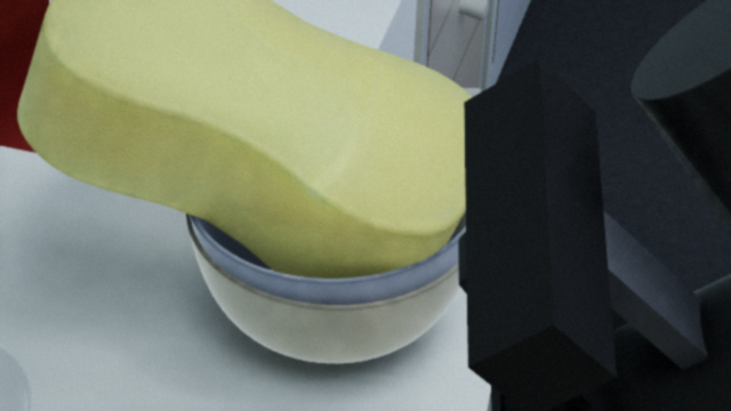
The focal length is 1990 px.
the spot at (564,250) or the spot at (348,200) nearer to camera
A. the spot at (348,200) B. the spot at (564,250)

B

I'm trying to figure out if the beige bowl @ (369,327) or the spot at (659,200) is closer to the camera. Which?
A. the spot at (659,200) B. the beige bowl @ (369,327)

B

Report the point-to-point distance between the beige bowl @ (369,327) and the spot at (348,200).
A. 32.5 centimeters B. 3.4 centimeters C. 15.2 centimeters D. 7.2 centimeters

D

